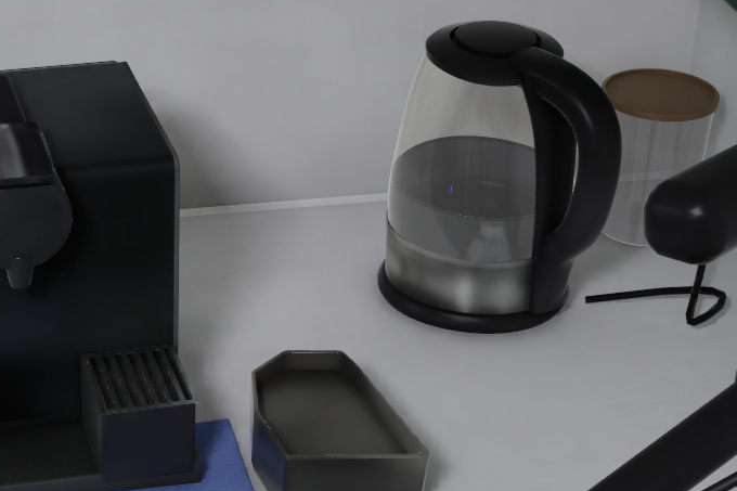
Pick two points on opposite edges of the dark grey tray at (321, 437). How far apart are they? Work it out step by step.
Actual span ≈ 12.6 cm
Edges: (250, 434), (415, 434)
Span in pixels = 415 − 250 = 165 px
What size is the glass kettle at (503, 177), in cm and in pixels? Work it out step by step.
Actual span ≈ 26.1 cm
Edges: (468, 332), (538, 29)
Span in pixels = √((538 − 468)² + (332 − 29)²) = 311 px
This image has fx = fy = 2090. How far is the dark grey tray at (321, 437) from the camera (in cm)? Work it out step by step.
Distance = focal length × actual span / span in pixels = 2090 × 12.6 / 165 = 159.6 cm
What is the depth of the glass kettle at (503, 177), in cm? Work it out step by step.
Distance = focal length × actual span / span in pixels = 2090 × 26.1 / 311 = 175.4 cm
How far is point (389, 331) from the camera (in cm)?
179.7
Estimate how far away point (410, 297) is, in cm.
181.4
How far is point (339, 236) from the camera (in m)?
1.95
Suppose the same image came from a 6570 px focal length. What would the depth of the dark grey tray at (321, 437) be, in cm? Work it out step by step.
Distance = focal length × actual span / span in pixels = 6570 × 12.6 / 165 = 501.7 cm
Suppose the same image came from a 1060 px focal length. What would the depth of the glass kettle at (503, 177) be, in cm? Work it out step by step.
Distance = focal length × actual span / span in pixels = 1060 × 26.1 / 311 = 89.0 cm
